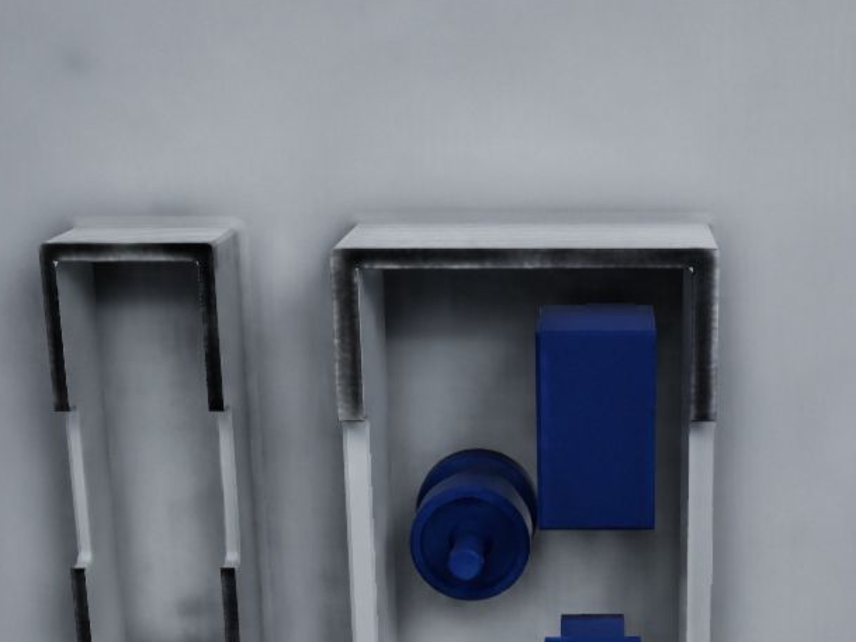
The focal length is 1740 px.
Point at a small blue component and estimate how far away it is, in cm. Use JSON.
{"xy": [471, 555], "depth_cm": 18.4}
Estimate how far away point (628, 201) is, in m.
0.194
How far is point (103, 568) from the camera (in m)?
0.200
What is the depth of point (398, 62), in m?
0.190
